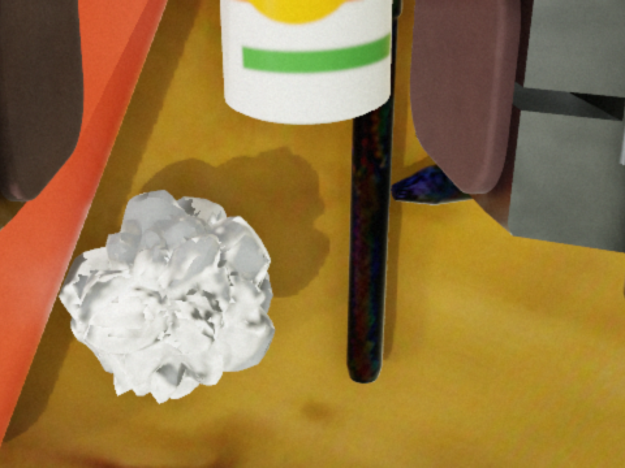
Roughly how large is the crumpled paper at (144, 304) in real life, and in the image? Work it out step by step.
Actual size ≈ 5.0 cm
Edge pixels: (76, 338), (264, 247)
Size in pixels = √((264 - 76)² + (338 - 247)²) = 209 px
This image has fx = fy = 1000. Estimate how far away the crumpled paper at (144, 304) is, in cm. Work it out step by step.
Distance from the camera = focal length · actual size / size in pixels = 1000 · 5.0 / 209 = 23.9 cm
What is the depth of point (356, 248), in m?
0.26
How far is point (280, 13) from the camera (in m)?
0.20
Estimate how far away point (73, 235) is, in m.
0.22
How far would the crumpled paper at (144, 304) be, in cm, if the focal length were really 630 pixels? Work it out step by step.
Distance from the camera = focal length · actual size / size in pixels = 630 · 5.0 / 209 = 15.1 cm
